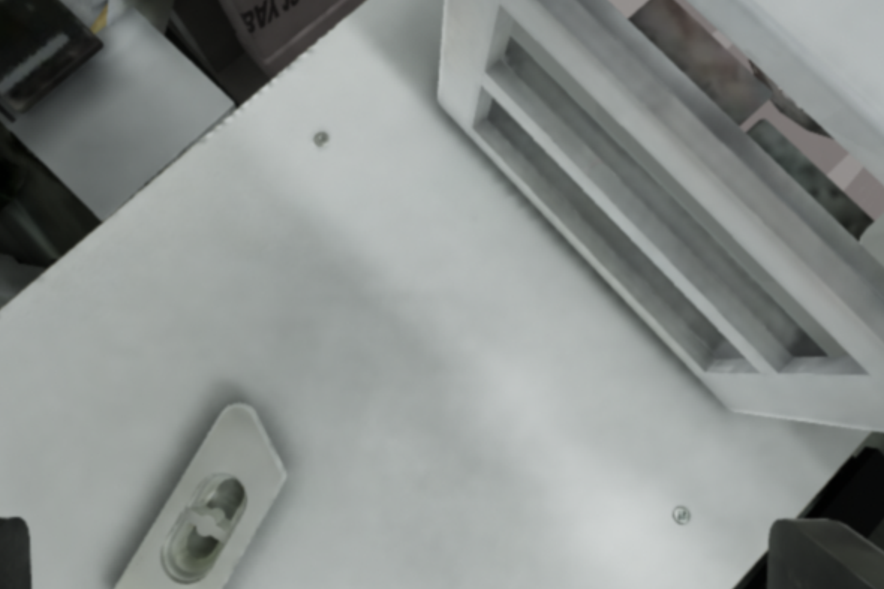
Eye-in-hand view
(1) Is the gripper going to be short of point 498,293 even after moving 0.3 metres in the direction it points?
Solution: No
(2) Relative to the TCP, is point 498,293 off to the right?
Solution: Yes
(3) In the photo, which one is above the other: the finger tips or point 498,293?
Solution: Point 498,293
